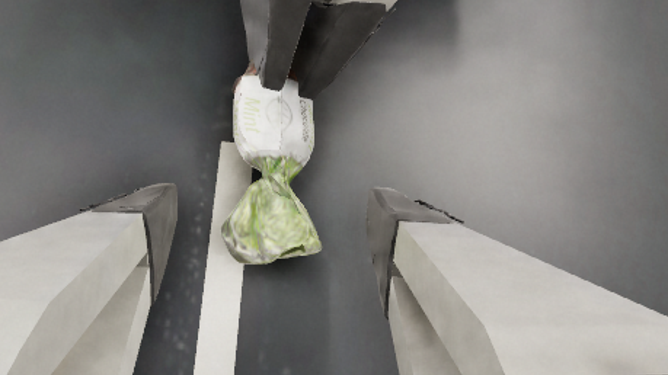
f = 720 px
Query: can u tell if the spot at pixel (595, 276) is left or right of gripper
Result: Right.
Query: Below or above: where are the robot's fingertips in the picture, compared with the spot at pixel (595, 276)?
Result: Above.
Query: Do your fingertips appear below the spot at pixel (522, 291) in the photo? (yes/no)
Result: No.
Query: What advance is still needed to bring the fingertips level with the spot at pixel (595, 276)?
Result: 1.6 cm.
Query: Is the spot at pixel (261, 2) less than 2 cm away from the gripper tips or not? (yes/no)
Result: No.
